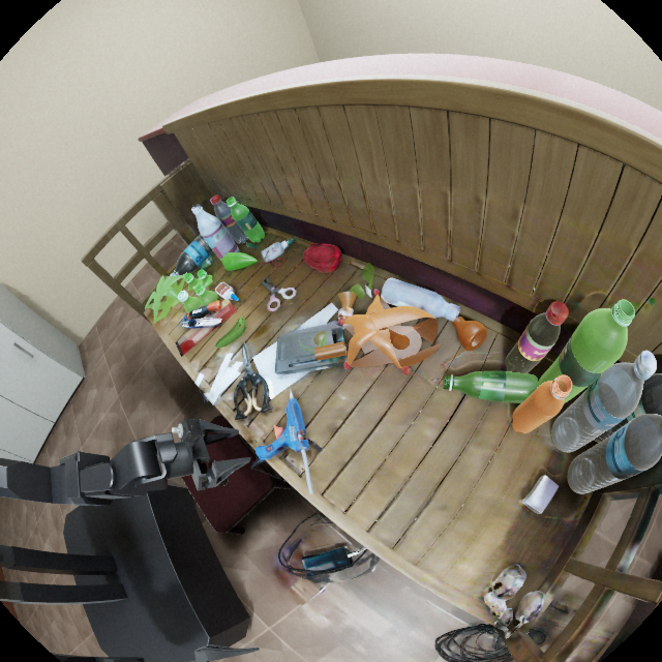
What's the range from the camera to the small white box seen at [543, 494]?
A. 53.5 cm
B. 20.3 cm
C. 86.9 cm
D. 33.0 cm
D
What's the range from the camera to the point at [535, 213]?
A. 26.5 cm
B. 55.0 cm
A
What's the range from the camera to the point at [424, 256]?
A. 47.0 cm
B. 28.7 cm
A
What's the range from the camera to the tall green bottle seen at [608, 327]?
A. 42.4 cm
B. 12.1 cm
C. 22.7 cm
C
What's the range from the camera to the standing water bottle seen at [612, 389]?
A. 23.2 cm
B. 15.9 cm
A
